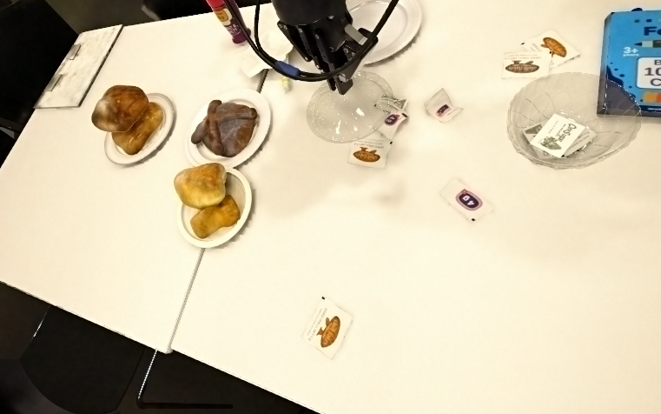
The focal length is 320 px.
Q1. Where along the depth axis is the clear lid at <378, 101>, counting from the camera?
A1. 16.7 inches

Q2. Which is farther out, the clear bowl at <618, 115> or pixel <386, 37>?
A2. pixel <386, 37>

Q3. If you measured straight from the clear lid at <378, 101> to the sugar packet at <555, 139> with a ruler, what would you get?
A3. 9.0 inches

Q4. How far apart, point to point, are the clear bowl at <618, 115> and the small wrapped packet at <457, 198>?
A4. 7.8 inches

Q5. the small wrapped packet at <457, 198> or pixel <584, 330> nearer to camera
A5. pixel <584, 330>

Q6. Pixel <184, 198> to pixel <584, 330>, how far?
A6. 21.0 inches

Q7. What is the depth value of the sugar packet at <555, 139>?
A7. 17.1 inches

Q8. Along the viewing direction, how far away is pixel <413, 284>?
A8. 16.9 inches

